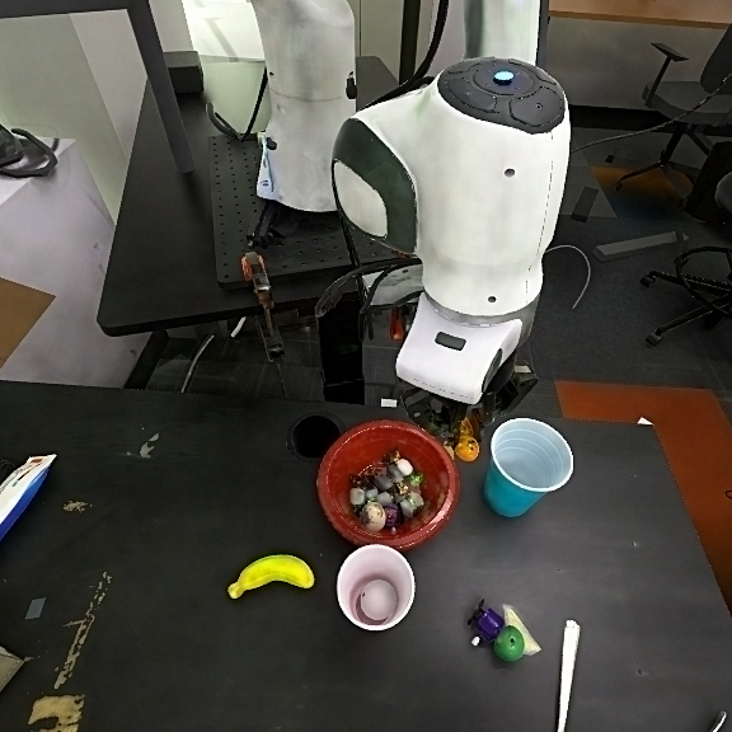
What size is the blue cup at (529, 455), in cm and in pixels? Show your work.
Actual span ≈ 12.4 cm
Edges: (484, 488), (560, 434)
Span in the image = √((560 - 484)² + (488 - 434)²) = 93 px
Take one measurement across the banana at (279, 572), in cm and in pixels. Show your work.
Actual span ≈ 8.0 cm
Edges: (239, 579), (309, 568)
Span in the image = √((309 - 239)² + (579 - 568)²) = 71 px
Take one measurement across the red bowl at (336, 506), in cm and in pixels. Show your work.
Actual span ≈ 17.6 cm
Edges: (317, 486), (458, 486)
Span in the image = 458 - 317 = 141 px
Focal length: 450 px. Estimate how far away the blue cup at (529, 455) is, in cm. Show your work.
Depth = focal length · actual span / span in the image = 450 · 12.4 / 93 = 60.0 cm
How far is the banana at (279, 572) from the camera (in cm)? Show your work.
Depth = focal length · actual span / span in the image = 450 · 8.0 / 71 = 50.7 cm
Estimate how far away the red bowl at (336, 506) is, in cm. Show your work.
Depth = focal length · actual span / span in the image = 450 · 17.6 / 141 = 56.2 cm
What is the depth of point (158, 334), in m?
1.684
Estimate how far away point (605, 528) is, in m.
0.591
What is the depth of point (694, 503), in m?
1.409
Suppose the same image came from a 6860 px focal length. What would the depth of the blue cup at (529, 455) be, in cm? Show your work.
Depth = focal length · actual span / span in the image = 6860 · 12.4 / 93 = 914.7 cm
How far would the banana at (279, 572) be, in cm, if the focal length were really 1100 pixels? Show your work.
Depth = focal length · actual span / span in the image = 1100 · 8.0 / 71 = 123.9 cm
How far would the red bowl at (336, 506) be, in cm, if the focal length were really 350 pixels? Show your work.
Depth = focal length · actual span / span in the image = 350 · 17.6 / 141 = 43.7 cm
